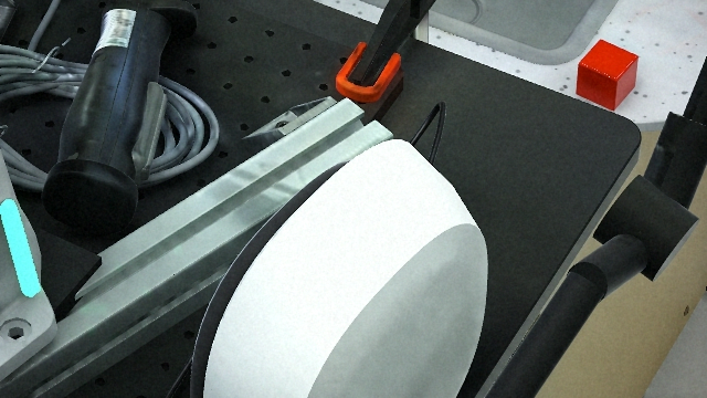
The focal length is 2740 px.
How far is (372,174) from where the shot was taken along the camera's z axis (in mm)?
1324

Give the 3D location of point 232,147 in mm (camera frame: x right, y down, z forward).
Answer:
(-69, -29, 1569)

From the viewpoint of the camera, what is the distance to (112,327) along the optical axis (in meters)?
1.437

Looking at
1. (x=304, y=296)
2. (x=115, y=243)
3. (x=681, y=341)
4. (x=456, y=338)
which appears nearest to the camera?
(x=304, y=296)

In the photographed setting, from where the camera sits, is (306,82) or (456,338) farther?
(306,82)

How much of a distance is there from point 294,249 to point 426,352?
4.00 inches

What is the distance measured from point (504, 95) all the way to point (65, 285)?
31.8 cm

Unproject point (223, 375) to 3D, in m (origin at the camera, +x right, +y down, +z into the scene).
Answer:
(-0.061, 0.083, 1.291)

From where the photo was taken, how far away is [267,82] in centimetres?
160.5

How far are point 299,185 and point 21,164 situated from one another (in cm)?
16.2

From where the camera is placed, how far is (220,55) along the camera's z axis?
5.316 feet

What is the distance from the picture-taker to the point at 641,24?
1.863m

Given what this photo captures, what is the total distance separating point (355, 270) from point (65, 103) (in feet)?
1.189

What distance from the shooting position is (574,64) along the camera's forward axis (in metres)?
1.836

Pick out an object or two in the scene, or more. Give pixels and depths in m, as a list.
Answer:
- grey cable (183,113): 1.569 m
- black cylindrical handle (135,35): 1.583 m
- red toy (597,82): 1.796 m

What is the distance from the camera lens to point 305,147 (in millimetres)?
1515

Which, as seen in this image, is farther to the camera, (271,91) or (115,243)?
(271,91)

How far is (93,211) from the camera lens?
4.931 ft
